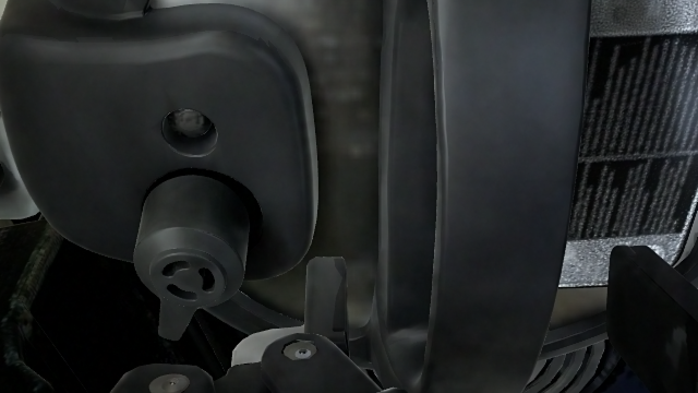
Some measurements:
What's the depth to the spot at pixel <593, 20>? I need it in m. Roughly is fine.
0.19
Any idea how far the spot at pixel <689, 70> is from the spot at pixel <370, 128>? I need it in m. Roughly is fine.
0.08
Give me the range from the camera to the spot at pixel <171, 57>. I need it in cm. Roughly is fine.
18
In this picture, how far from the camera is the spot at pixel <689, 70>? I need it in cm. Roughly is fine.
20
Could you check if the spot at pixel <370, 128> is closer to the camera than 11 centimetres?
nope
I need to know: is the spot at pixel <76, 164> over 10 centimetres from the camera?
yep
